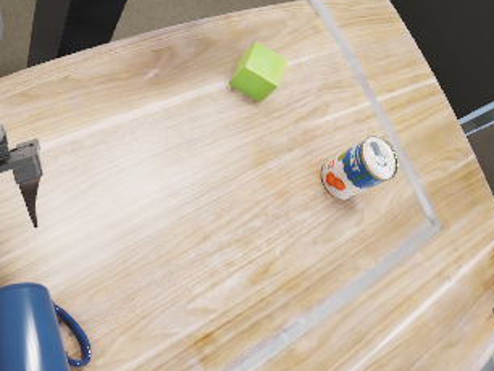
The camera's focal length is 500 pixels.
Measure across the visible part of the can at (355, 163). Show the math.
Physical span: about 6.3 cm
Edges: (348, 148), (368, 188)
Span in pixels = sqrt((368 - 348)^2 + (188 - 148)^2) = 45 px
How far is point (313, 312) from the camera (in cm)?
67.9
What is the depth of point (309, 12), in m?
0.79
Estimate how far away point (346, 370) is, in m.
0.68
